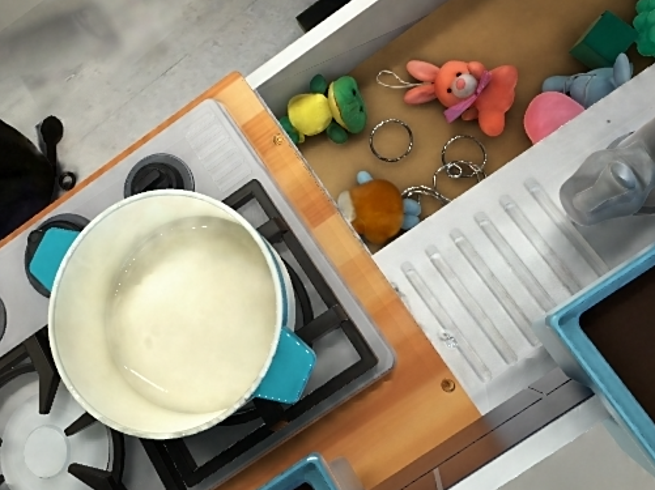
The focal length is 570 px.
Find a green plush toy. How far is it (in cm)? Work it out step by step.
Location: (310, 107)
Edges: (287, 110), (366, 108)
Apparent size = √((366 − 287)² + (110 − 108)²) = 79 px
Physical size ≈ 6.2 cm
Depth = focal length × physical size ÷ apparent size = 570 × 6.2 ÷ 79 = 44.7 cm
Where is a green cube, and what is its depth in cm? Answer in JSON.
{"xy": [603, 32], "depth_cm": 42.7}
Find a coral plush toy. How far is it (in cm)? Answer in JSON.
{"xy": [470, 81], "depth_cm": 42.5}
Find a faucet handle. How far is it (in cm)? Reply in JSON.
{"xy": [609, 177], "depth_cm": 25.7}
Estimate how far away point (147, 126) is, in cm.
105.2
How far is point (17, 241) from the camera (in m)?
0.400
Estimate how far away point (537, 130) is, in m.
0.427
